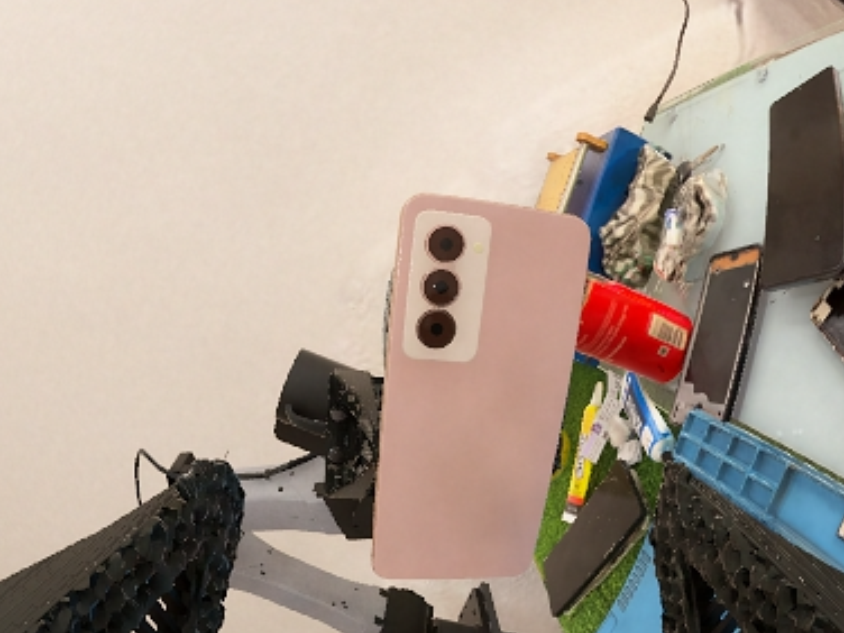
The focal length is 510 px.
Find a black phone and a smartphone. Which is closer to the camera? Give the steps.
Black phone: pixel (820, 248), depth ≈ 23.3 cm
Smartphone: pixel (470, 405), depth ≈ 19.3 cm
Comparison: 19.3 < 23.3
Closer to the camera: smartphone
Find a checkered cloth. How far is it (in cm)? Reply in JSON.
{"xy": [625, 232], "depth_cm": 50.0}
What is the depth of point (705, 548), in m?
0.079
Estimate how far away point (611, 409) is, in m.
0.496
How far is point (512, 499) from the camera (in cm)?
20.8
